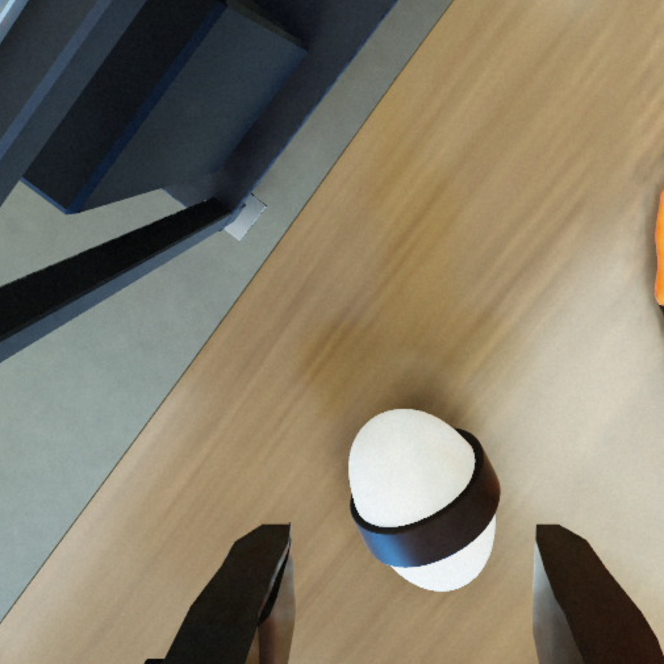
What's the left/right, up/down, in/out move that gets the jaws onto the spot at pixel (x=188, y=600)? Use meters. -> left by 0.07, down by 0.04 and forward by 0.05
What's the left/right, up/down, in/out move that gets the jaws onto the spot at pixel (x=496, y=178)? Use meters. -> right by 0.02, up by 0.09 and forward by 0.05
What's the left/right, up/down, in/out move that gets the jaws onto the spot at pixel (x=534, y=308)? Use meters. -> right by 0.03, up by 0.05 and forward by 0.05
